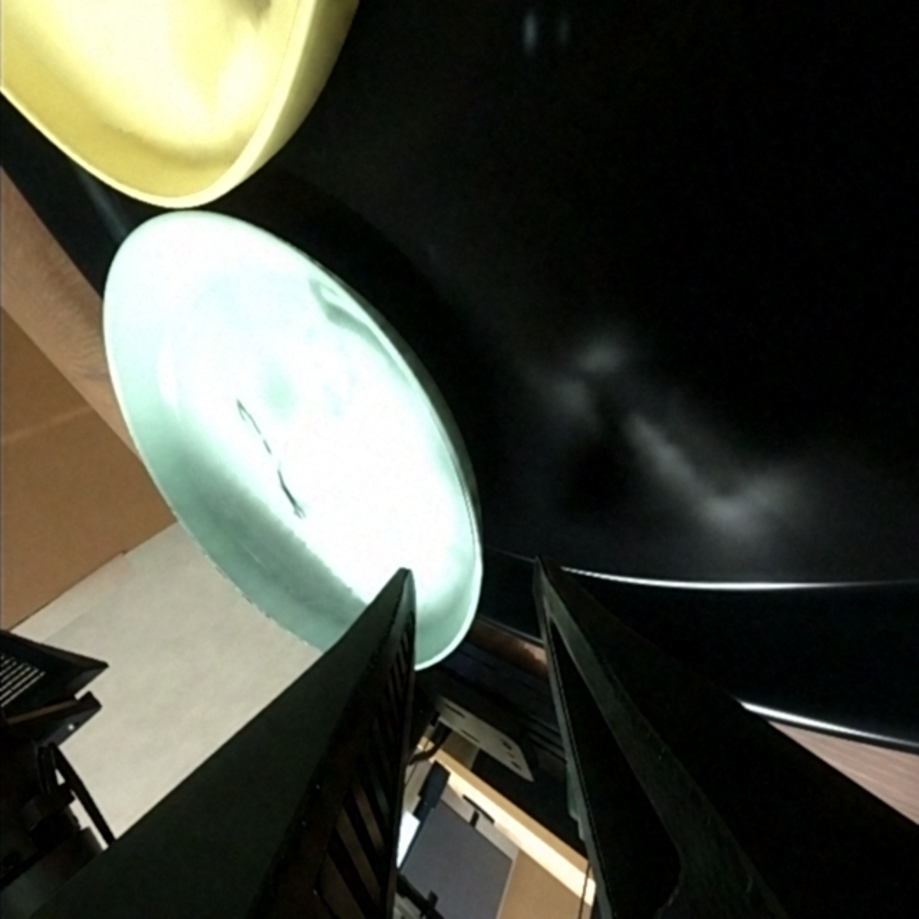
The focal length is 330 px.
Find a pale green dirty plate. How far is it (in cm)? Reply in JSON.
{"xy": [198, 359], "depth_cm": 14.3}
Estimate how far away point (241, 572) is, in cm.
18.7
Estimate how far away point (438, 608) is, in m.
0.138
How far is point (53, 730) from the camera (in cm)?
18.6
